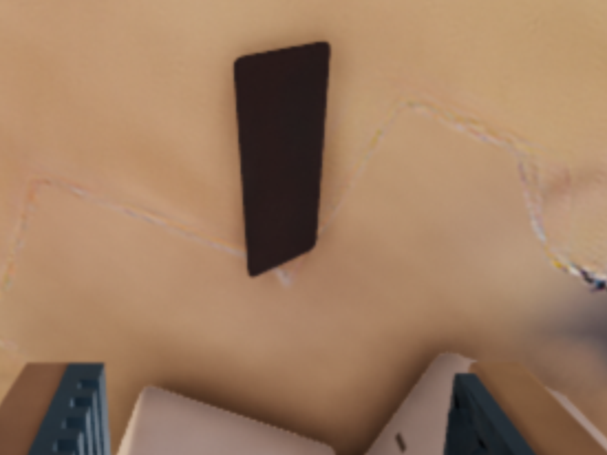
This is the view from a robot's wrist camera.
What depth does the camera see the surface at (338,347) at, in millimeters? 172
Roughly how much farther back than the surface at (480,409) is the surface at (221,113), in millimeters? 83
What's the camera's distance to the flat black strip near (270,215), in millimeters? 160
The flat black strip near (270,215) and the surface at (334,51): distance, in millimeters? 37
Please report the distance between the lens and the surface at (389,102). Answer in millimeters. 159
Find the distance between the surface at (208,104) and the camera. Answer in millimeters. 155
Is the distance from the camera to the surface at (334,51) greater than the distance to the surface at (533,411)? Yes or no? yes
